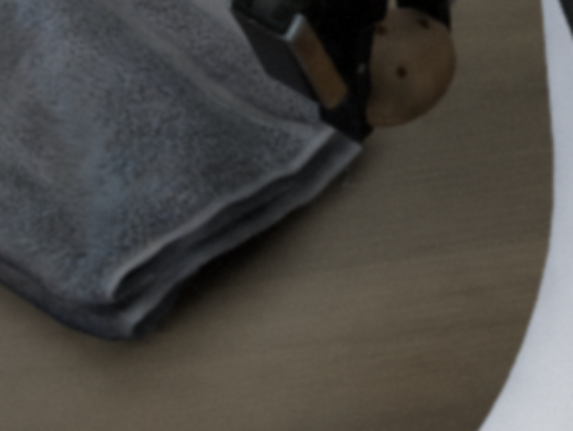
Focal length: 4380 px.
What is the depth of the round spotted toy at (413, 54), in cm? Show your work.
Real span ≈ 4.5 cm
Edges: (408, 122), (417, 9)
Span in the image = √((417 - 408)² + (122 - 9)²) = 113 px
Distance = focal length · real span / span in the image = 4380 · 4.5 / 113 = 174.4 cm
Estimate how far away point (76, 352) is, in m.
1.737
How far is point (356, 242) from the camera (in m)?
1.761
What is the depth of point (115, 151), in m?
1.771
